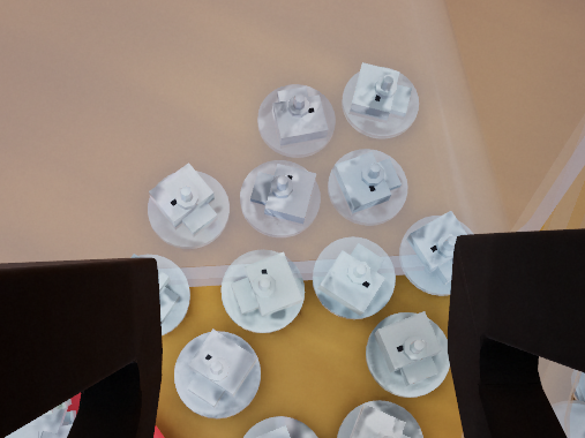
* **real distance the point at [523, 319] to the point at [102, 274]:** 1.4 inches.
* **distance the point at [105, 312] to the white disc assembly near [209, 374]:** 9.3 inches.
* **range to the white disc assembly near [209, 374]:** 11.8 inches.
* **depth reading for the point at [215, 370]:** 11.5 inches.
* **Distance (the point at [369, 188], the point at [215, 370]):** 3.7 inches.
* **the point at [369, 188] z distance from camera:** 12.9 inches.
